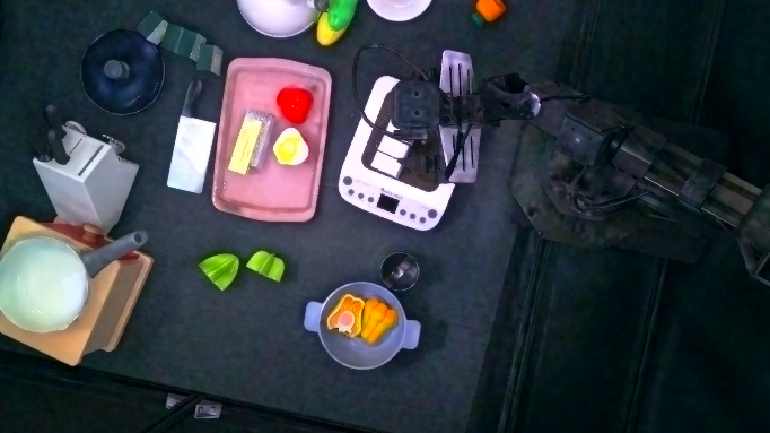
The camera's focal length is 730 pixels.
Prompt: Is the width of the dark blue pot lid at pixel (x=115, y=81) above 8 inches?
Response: No

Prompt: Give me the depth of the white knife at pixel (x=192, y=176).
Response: 41.0 inches

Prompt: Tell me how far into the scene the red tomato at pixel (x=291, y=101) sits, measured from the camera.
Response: 39.7 inches

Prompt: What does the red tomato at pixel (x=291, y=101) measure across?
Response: 2.0 inches

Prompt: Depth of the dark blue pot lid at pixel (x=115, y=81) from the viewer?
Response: 40.4 inches

